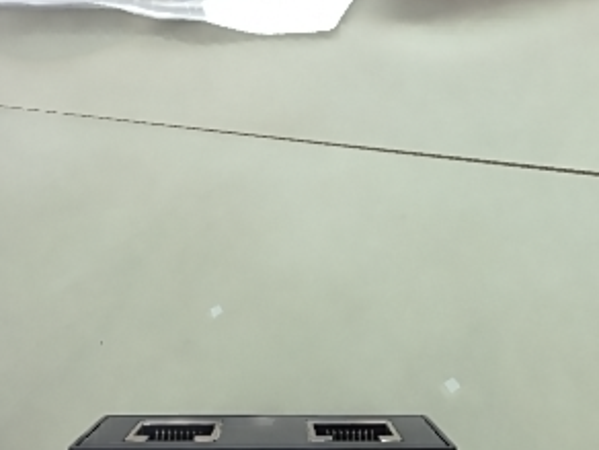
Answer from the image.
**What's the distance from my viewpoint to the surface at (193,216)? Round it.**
0.29 m.

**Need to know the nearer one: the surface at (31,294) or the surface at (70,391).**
The surface at (70,391).

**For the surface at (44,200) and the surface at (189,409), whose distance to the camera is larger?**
The surface at (44,200).

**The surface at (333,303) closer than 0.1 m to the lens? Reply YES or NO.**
NO.

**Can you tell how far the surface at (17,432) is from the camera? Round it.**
0.24 m.

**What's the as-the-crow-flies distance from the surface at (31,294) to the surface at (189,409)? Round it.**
0.11 m.

